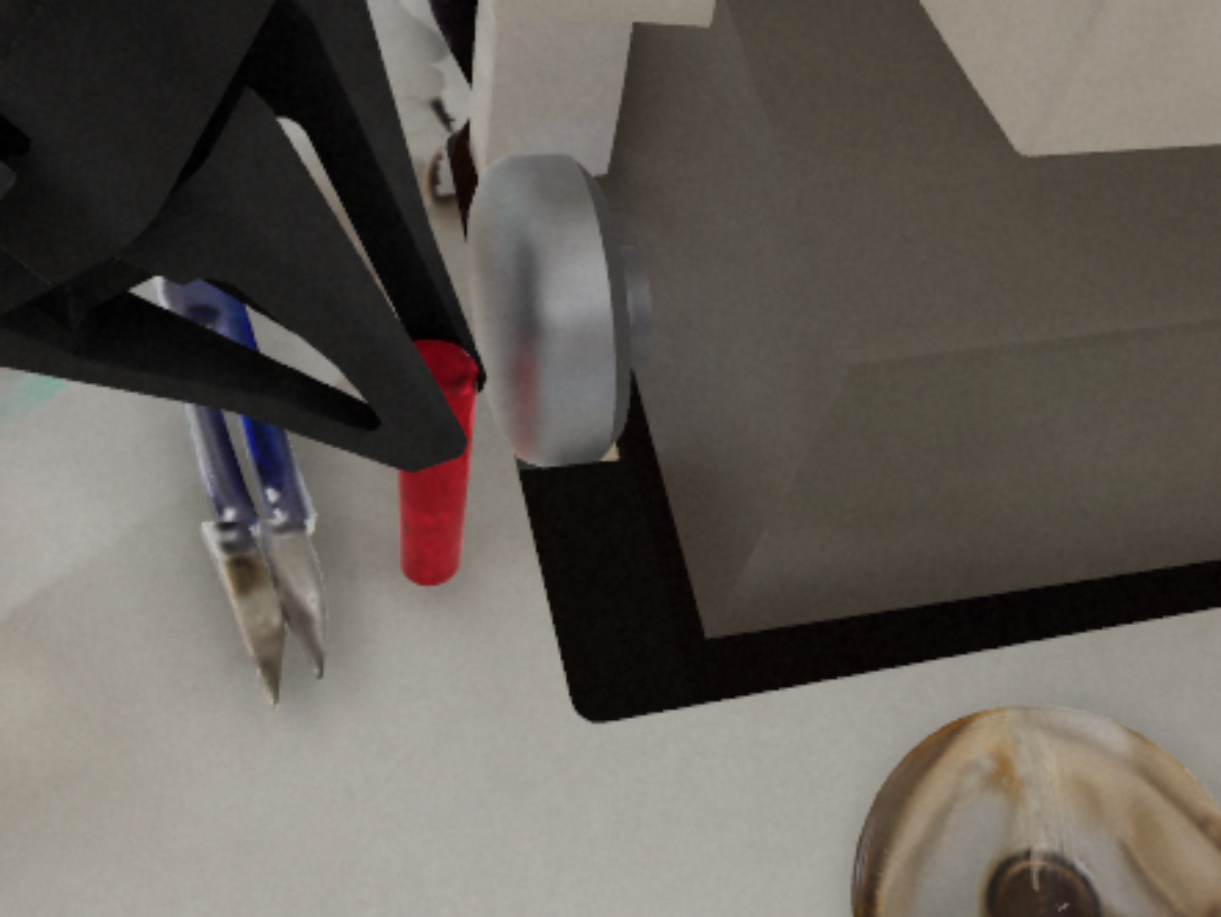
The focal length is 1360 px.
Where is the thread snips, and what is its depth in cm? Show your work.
Position in the image: (261, 622)
Endpoints: (212, 560), (314, 523)
Span in pixels = √((314 − 212)² + (560 − 523)²) = 109 px
Real span ≈ 2.2 cm
Distance from the camera = focal length × real span ÷ span in pixels = 1360 × 2.2 ÷ 109 = 27.4 cm
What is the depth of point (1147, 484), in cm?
29.5
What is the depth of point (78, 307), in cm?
20.7
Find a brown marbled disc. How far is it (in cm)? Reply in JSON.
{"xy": [1100, 879], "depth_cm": 29.7}
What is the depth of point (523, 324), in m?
0.24
